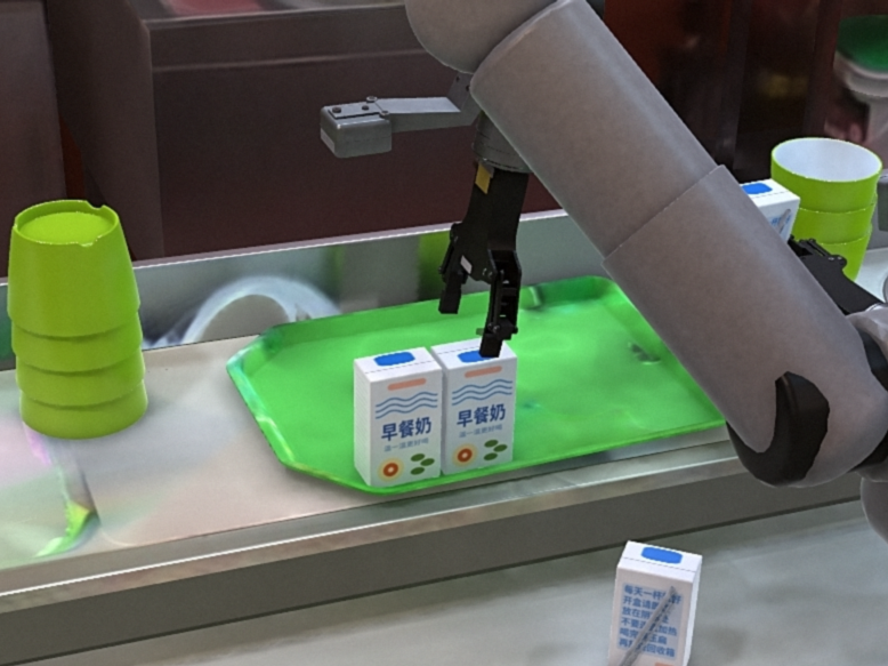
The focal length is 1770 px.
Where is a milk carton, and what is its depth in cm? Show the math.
Location: (395, 409)
Endpoints: (354, 417), (441, 417)
Apparent size = 441 - 354 = 87 px
Physical size: about 7.2 cm
Depth = focal length * physical size / apparent size = 1770 * 7.2 / 87 = 146.5 cm
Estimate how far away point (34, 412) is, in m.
1.497
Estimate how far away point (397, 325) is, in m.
1.687
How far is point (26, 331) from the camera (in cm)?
145.7
